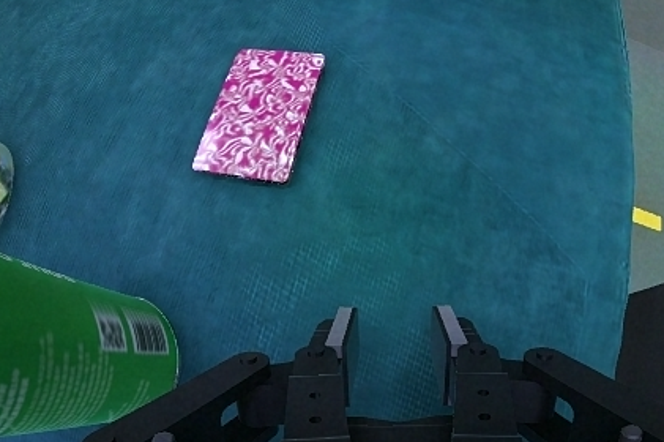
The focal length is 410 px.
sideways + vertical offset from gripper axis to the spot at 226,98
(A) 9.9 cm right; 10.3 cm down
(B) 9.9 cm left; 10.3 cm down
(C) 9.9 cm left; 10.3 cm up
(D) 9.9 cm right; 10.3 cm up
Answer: C
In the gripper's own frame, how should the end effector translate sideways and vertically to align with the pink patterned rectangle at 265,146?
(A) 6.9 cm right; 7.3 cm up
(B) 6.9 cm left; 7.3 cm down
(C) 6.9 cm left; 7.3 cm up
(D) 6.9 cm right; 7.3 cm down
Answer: C
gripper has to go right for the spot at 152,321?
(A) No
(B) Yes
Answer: A
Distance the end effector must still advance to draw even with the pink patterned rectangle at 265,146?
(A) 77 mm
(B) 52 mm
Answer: A
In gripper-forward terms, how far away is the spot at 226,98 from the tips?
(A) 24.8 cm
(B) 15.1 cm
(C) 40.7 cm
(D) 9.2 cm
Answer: D
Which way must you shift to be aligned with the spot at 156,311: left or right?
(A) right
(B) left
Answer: B
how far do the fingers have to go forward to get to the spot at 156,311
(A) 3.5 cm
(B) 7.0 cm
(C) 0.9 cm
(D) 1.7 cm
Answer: A
